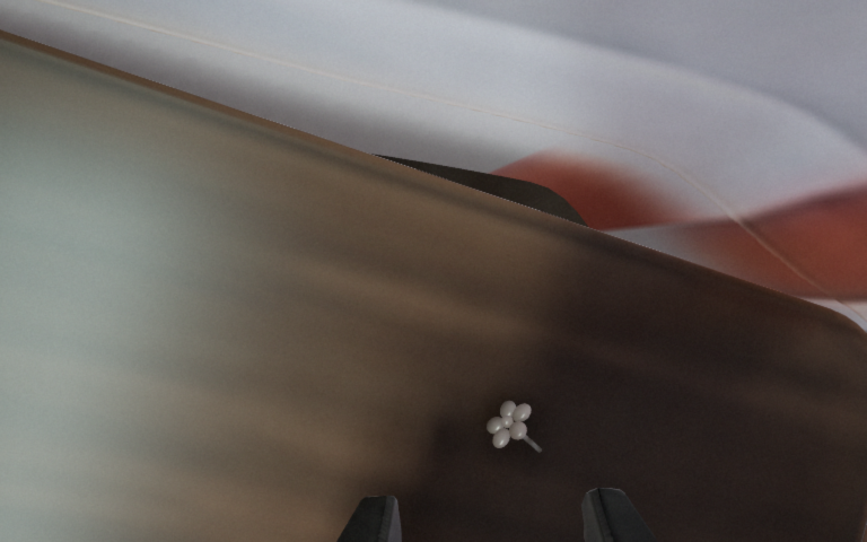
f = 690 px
Which way must you shift to be aligned with pixel [728, 462]: left or right? -> Right
how much distance between gripper fingers and the flower stud earring -> Roughly 4.6 cm
what depth is pixel [728, 462] at -> Roughly 15.9 cm
Is the gripper lined up with pixel [839, 449] to within 4 cm? True or false? -> False
Compute the distance along the gripper's forward axis from the finger tips to pixel [839, 449]. -> Roughly 5.5 cm
In 3D, how far are the fingertips from pixel [559, 483]? -> Roughly 5.7 cm
